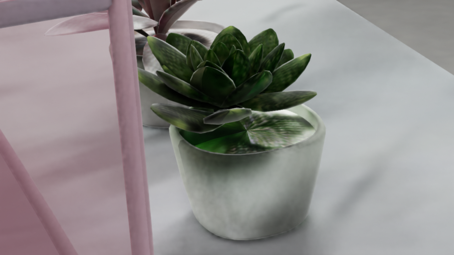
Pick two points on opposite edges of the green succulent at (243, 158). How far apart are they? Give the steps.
Real size ≈ 8.1 cm
Opposite edges: (218, 34), (259, 238)
Apparent size = sqrt((259 - 218)^2 + (238 - 34)^2) = 208 px
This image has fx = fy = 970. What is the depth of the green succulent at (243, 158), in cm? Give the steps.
Distance from the camera = focal length * real size / apparent size = 970 * 8.1 / 208 = 37.8 cm
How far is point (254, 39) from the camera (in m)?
0.39
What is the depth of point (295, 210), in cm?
37.7
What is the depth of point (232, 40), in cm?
37.7
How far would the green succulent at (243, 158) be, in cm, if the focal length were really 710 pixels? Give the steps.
Distance from the camera = focal length * real size / apparent size = 710 * 8.1 / 208 = 27.6 cm
